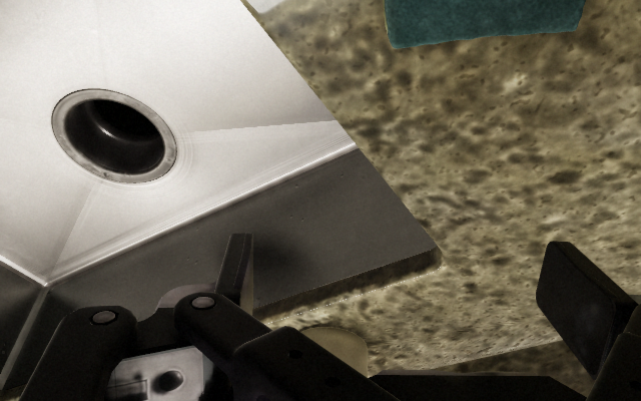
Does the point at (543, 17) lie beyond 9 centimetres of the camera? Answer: yes
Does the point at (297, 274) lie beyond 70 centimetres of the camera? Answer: no
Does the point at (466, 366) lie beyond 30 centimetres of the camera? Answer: yes
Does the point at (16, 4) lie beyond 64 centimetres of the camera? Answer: no
